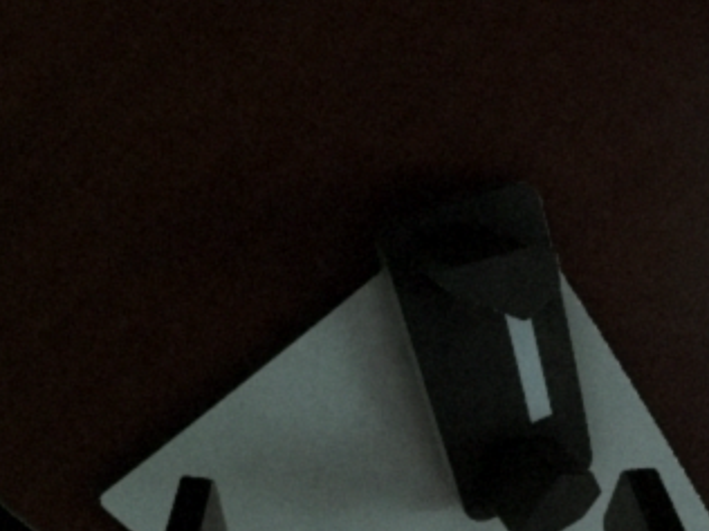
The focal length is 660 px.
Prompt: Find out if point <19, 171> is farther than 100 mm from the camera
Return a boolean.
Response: True

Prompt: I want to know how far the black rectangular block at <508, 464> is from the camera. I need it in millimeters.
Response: 249 mm.

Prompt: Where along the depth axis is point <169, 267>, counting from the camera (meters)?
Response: I'd say 0.230 m.

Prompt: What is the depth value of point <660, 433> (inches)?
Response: Looks like 11.4 in.

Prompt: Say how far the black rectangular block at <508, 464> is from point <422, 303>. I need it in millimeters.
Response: ~77 mm

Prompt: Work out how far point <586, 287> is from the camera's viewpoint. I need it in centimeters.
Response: Its depth is about 26.8 cm.

